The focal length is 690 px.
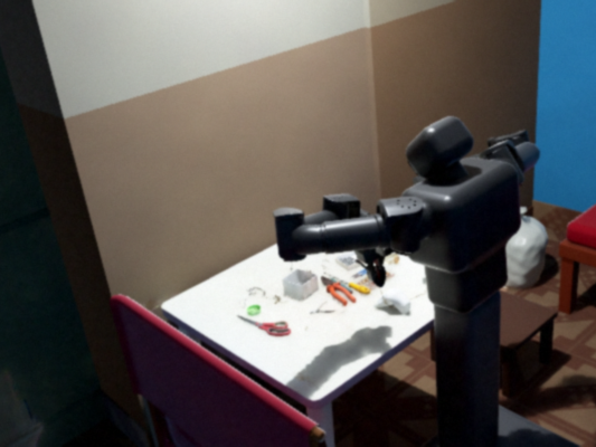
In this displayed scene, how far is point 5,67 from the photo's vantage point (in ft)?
7.636

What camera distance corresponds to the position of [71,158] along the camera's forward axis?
86.61 inches

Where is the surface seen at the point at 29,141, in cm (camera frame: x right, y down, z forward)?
(-95.4, -29.2, 243.5)

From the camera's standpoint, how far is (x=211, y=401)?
1.553 metres

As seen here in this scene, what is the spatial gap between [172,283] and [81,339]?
0.546m

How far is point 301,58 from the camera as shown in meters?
2.680

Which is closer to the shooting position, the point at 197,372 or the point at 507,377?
the point at 197,372

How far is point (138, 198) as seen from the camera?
2.370 metres

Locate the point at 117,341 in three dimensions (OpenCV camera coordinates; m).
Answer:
(-0.664, 0.435, 2.537)

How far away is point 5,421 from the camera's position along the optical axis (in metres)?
2.664

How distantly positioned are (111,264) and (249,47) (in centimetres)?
92.0

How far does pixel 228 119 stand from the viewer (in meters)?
2.531

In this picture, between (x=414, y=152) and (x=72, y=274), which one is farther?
(x=72, y=274)

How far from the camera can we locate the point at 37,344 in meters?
2.677

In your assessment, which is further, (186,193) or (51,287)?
(51,287)

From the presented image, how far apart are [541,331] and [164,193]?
1.683 metres

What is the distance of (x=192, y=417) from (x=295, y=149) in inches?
54.07

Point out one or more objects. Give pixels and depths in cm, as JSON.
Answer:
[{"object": "white cushion", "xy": [390, 298], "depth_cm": 228.3}, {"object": "orange pliers", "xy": [336, 286], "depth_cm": 246.0}, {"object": "open square box", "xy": [312, 284], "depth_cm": 245.4}, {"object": "red scissors", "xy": [273, 327], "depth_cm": 228.5}]
